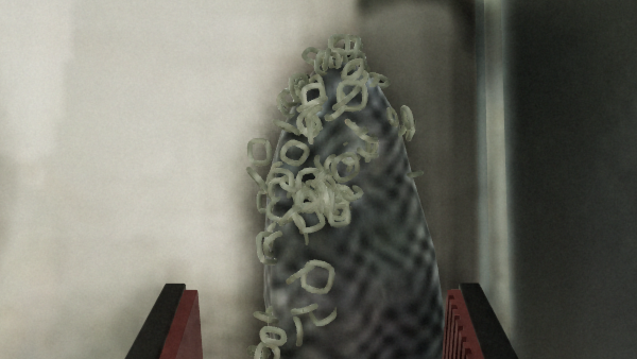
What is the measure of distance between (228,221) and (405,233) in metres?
0.054

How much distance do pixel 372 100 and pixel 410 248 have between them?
1.57 inches

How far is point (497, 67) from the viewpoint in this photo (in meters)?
0.231

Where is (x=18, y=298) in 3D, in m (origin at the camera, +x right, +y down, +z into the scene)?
(-0.082, 0.033, 0.197)

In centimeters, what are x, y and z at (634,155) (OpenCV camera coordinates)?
(7.4, -0.6, 16.7)

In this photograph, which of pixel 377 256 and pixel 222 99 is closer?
pixel 377 256

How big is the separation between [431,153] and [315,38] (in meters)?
0.051

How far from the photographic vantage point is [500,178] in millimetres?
225

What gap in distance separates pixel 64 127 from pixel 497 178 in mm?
131

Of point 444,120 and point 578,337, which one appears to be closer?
point 578,337

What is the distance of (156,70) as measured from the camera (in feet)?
0.698

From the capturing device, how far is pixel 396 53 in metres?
0.228

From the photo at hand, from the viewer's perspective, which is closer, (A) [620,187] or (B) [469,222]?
(A) [620,187]

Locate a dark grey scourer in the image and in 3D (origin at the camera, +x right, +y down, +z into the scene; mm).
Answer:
(345,254), at (7, 19, 181)

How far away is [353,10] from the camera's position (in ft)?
0.745

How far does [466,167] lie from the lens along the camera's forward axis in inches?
8.93

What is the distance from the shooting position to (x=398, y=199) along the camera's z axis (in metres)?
0.192

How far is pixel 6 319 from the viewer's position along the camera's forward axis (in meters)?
0.196
